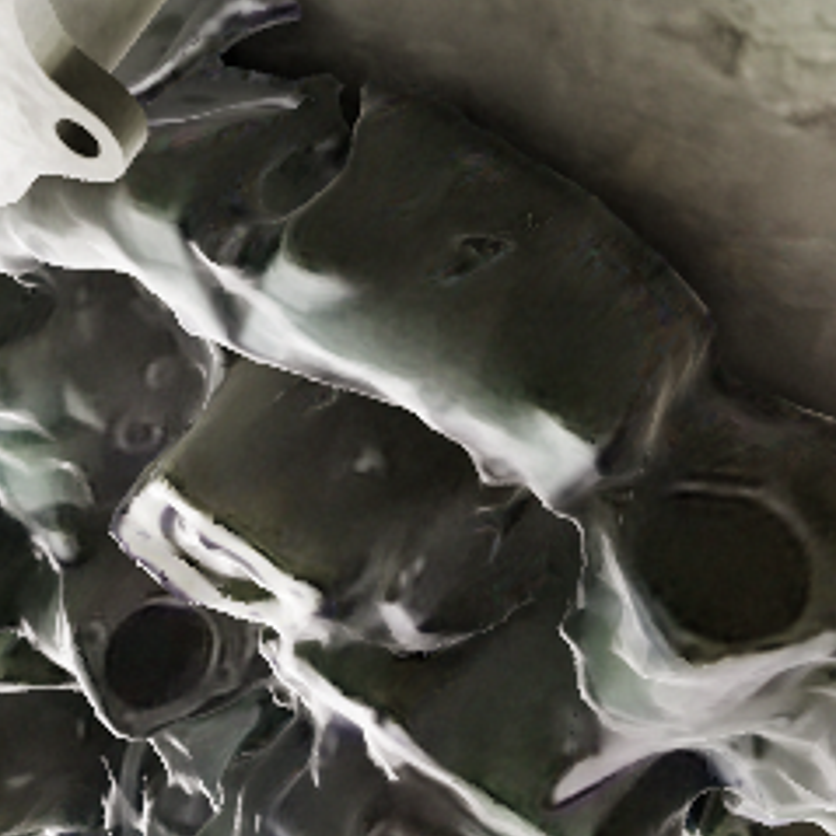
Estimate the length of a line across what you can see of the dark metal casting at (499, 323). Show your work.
True size ~ 14.0 cm
Endpoints: (297, 197), (660, 424)
Size in pixels = sqrt((660 - 297)**2 + (424 - 197)**2) = 428 px
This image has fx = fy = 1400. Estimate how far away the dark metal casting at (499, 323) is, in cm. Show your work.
Distance from the camera = focal length * true size / size in pixels = 1400 * 14.0 / 428 = 45.8 cm
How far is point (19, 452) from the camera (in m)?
0.609
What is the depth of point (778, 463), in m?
0.504
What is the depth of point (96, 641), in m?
0.619
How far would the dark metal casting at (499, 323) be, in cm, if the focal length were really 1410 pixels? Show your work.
Distance from the camera = focal length * true size / size in pixels = 1410 * 14.0 / 428 = 46.1 cm
